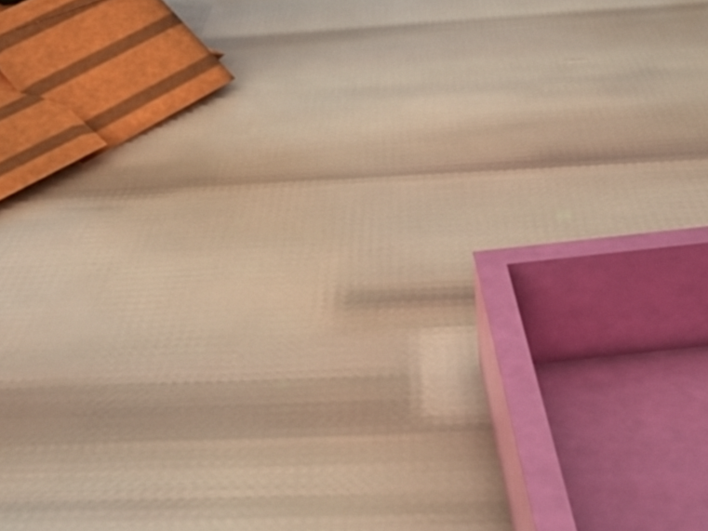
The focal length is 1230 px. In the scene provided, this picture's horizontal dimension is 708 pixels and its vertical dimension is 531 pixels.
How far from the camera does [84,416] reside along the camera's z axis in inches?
13.94

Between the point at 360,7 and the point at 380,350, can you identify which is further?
the point at 360,7

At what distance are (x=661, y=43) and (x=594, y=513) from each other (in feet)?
0.922

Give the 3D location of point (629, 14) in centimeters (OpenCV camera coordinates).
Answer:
(12.2, -11.1, 54.9)

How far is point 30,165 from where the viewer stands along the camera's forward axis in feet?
1.531

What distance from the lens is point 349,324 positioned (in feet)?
1.241

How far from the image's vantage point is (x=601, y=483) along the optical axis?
1.000 ft

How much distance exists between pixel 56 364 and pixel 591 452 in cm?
16.5

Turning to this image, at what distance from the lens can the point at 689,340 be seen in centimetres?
34.4

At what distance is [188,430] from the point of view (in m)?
0.344

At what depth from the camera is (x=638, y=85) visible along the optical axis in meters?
0.491

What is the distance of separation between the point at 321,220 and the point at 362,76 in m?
0.115

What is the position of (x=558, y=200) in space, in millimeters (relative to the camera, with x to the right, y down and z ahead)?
(71, -22, 426)

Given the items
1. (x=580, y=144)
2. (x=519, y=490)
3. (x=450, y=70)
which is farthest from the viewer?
(x=450, y=70)

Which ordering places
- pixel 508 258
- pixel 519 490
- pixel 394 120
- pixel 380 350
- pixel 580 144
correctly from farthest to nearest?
pixel 394 120
pixel 580 144
pixel 380 350
pixel 508 258
pixel 519 490

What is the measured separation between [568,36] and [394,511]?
29.0cm

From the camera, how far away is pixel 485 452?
0.325 meters

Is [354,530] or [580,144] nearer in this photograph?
[354,530]

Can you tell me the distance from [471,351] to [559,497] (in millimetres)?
110

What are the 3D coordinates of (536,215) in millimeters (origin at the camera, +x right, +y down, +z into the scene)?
(62, -17, 419)

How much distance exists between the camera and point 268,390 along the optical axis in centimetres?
35.6

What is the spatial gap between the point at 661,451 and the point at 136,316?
6.74 inches
